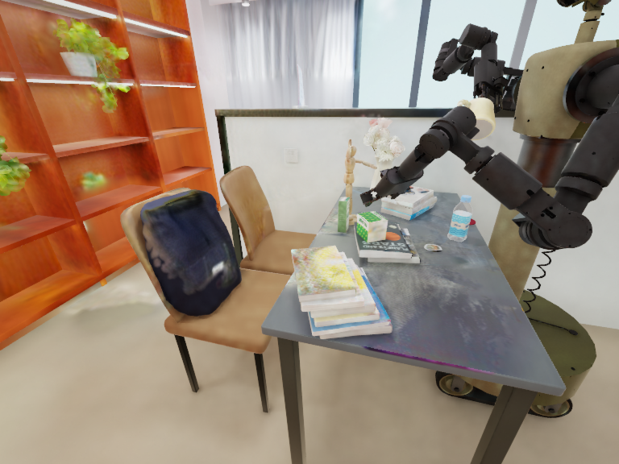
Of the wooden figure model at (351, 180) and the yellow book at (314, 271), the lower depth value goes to the yellow book.
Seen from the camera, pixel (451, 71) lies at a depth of 111.5 centimeters.
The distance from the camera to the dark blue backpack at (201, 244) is 111.3 centimeters.
